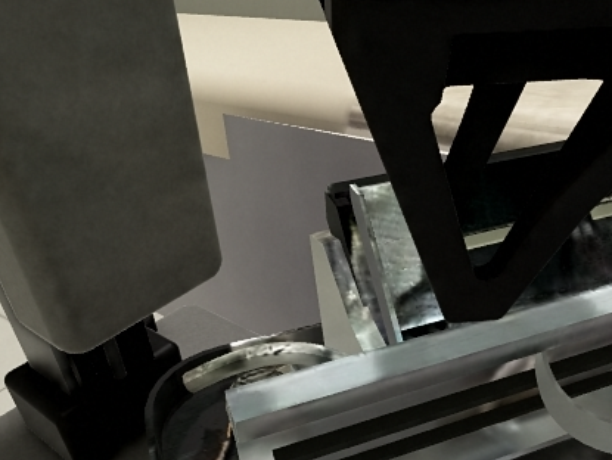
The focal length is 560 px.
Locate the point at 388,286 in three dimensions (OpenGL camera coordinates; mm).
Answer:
(37, -25, -246)

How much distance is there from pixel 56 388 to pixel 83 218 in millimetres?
292

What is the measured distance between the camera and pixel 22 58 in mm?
358

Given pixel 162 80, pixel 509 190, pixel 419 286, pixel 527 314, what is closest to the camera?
pixel 527 314

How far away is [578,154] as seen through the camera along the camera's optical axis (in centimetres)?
10.8

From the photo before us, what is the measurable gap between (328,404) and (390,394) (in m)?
0.019

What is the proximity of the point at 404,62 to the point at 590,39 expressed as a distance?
3.2 centimetres

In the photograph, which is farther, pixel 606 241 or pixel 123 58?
pixel 123 58

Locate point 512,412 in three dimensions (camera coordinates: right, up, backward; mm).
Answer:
(74, -65, -189)

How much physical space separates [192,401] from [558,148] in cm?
22.8

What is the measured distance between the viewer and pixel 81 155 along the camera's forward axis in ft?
1.307

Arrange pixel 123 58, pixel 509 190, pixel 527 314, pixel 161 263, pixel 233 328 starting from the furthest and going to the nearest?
pixel 233 328
pixel 161 263
pixel 123 58
pixel 509 190
pixel 527 314

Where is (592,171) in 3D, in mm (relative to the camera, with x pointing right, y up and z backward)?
(54, 11, -104)

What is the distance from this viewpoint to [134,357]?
0.637 meters

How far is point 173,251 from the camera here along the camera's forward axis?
0.477m

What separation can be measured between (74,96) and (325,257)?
0.231 meters

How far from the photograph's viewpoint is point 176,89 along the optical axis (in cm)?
44.5

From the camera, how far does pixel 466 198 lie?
0.171 meters

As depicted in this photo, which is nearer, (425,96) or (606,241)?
(425,96)

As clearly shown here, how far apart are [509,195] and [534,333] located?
4.67 inches

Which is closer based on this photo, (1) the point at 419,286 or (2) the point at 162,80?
(1) the point at 419,286

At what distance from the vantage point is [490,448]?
0.613ft

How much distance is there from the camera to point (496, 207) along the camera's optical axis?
0.268 m
